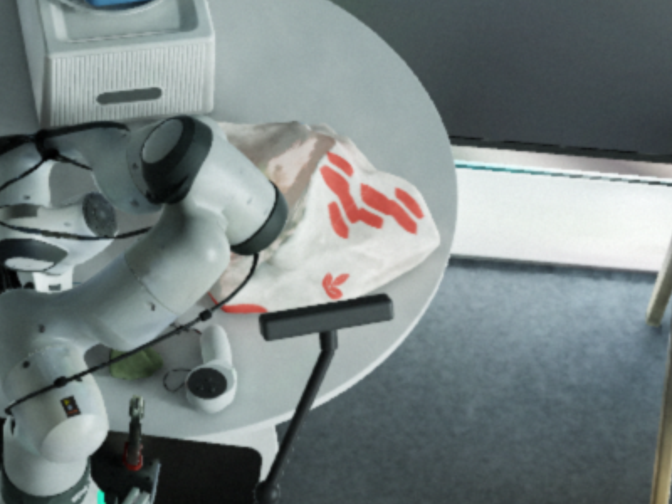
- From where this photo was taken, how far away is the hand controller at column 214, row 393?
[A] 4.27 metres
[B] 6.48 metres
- A
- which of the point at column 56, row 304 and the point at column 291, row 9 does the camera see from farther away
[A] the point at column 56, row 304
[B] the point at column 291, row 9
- B
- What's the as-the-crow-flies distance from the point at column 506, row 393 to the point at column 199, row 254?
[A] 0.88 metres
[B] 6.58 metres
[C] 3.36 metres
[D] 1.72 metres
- D
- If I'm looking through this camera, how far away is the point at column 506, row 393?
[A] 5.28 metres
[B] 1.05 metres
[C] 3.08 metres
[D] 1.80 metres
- A
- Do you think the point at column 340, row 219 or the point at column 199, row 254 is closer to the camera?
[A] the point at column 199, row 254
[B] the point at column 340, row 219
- A
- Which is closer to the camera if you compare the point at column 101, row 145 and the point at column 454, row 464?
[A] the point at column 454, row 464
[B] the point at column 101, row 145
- B
